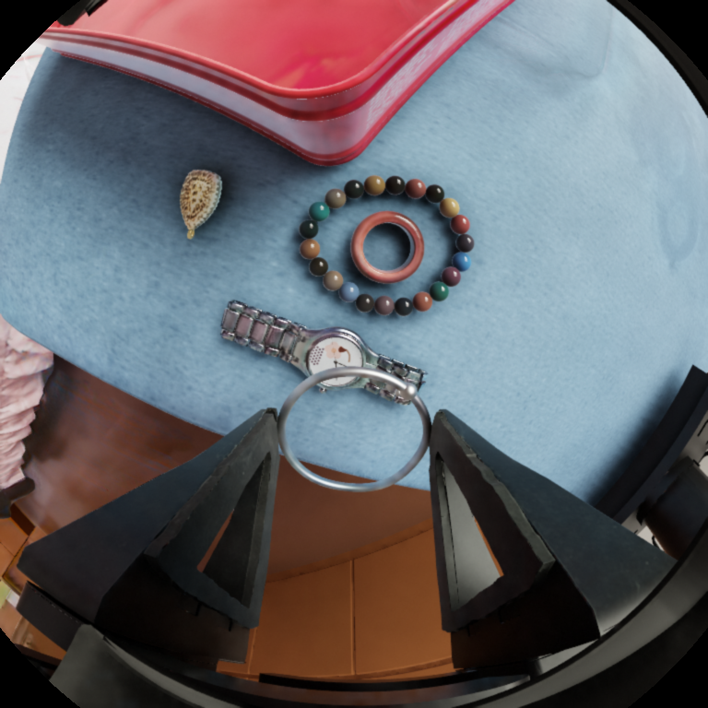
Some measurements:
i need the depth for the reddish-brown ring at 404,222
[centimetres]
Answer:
10.9 cm
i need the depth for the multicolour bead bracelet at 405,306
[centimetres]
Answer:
12.2 cm
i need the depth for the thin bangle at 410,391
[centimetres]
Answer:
8.7 cm
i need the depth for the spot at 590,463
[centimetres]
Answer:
17.6 cm
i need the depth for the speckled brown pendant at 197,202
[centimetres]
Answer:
10.4 cm
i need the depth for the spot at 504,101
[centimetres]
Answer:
9.3 cm
